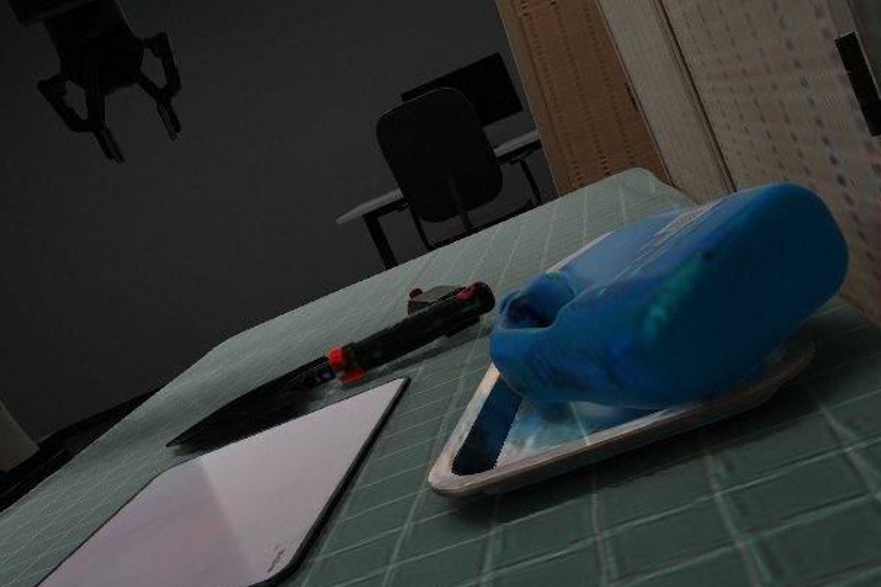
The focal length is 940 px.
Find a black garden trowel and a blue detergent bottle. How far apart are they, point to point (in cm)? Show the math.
Black garden trowel: at (382, 353), depth ≈ 78.7 cm
Blue detergent bottle: at (644, 305), depth ≈ 40.2 cm
Offset across the image ≈ 17.9 cm
Depth offset = 78.7 − 40.2 = 38.5 cm
Straight-line distance = √(offset across the image² + depth offset²) = √(17.9² + 38.5²) = 42.5 cm
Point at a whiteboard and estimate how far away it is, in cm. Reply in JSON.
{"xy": [249, 541], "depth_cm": 50.7}
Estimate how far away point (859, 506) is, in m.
0.306
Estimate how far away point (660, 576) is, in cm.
31.5
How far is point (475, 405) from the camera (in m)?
0.525
